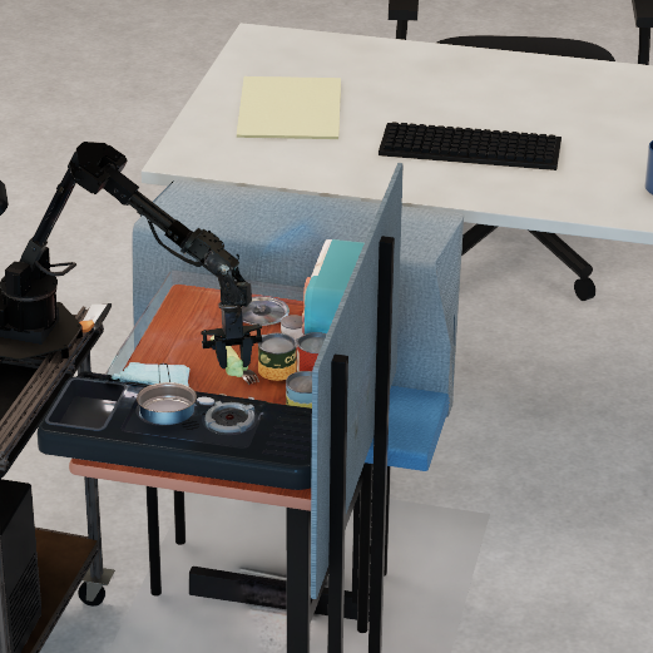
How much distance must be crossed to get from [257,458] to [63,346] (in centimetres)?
49.7

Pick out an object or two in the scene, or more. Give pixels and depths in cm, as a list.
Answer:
- silver pot [176, 396]: 341.3 cm
- computer keyboard [415, 138]: 422.5 cm

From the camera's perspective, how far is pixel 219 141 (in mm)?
4253

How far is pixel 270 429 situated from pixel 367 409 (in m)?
0.23

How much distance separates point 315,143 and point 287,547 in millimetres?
1152

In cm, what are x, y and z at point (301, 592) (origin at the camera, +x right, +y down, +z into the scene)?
(-4.1, 43.4, 339.8)

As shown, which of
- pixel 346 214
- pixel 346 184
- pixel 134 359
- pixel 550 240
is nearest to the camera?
pixel 134 359

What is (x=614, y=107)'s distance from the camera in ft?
14.44

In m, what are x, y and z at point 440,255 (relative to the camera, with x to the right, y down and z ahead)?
(0.207, -0.130, 3.786)

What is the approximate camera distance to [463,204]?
4.03 meters

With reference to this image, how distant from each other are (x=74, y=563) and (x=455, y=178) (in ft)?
3.47

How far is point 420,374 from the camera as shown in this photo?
388.2cm

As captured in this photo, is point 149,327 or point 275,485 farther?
point 149,327

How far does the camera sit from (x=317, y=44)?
4.66 metres

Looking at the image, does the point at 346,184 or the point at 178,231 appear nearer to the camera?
the point at 178,231

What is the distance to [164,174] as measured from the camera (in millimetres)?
4130

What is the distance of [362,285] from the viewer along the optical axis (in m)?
3.31

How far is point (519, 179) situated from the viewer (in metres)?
4.12
